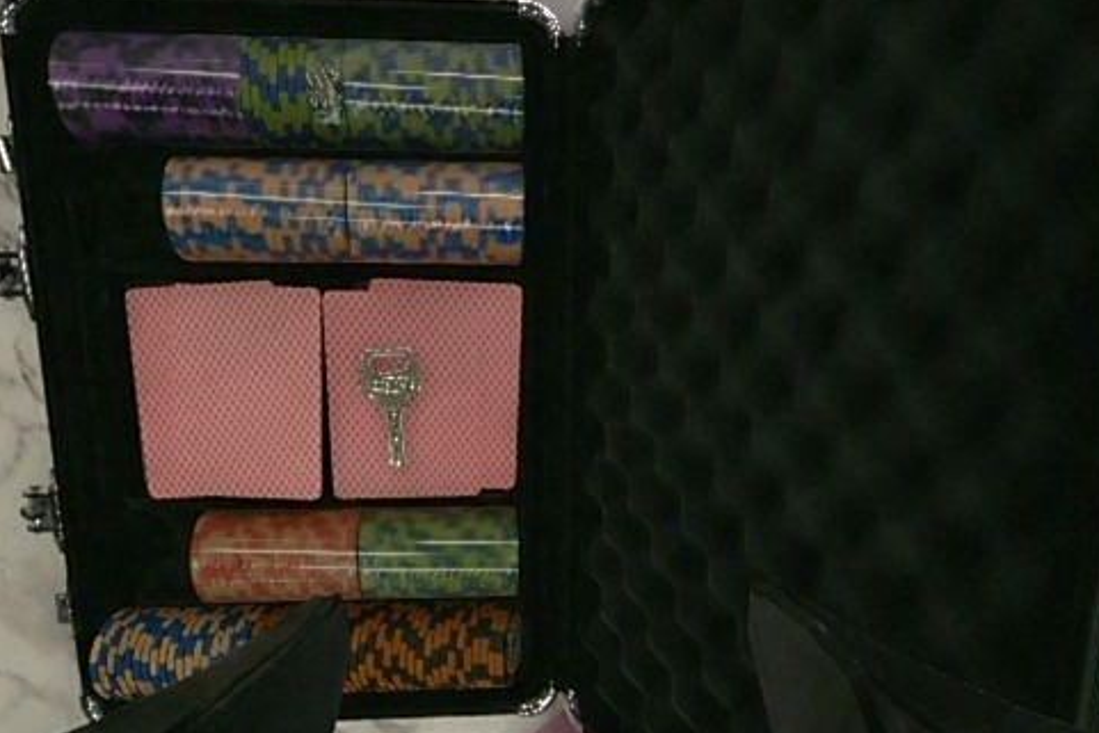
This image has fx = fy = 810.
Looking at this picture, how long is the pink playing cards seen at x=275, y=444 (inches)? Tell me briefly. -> Around 3.5 in long.
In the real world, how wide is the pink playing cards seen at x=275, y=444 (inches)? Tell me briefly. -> 2.4 in
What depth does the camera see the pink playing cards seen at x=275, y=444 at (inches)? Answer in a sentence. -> I'd estimate 13.4 in.
